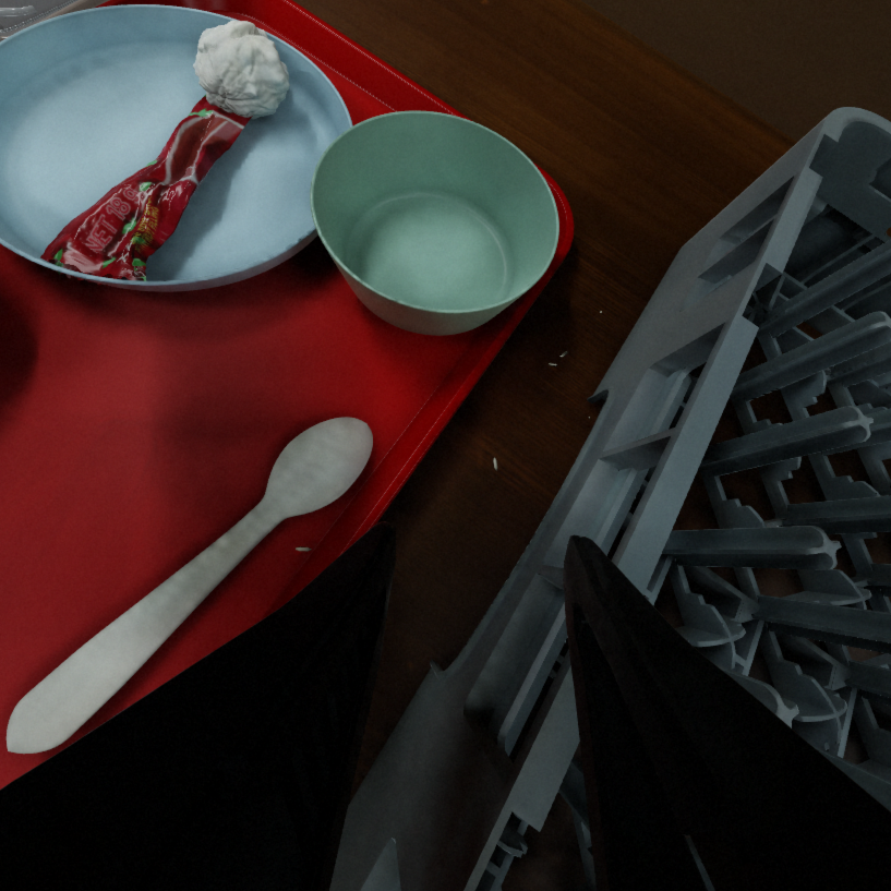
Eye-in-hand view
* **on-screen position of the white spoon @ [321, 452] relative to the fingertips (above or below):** Above.
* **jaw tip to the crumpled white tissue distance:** 11.0 inches.
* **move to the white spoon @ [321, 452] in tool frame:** Left by 2.8 inches, down by 1.3 inches, forward by 3.4 inches.
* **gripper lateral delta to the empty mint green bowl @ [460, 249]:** Left by 0.7 inches.
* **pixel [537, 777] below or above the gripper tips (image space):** Below.
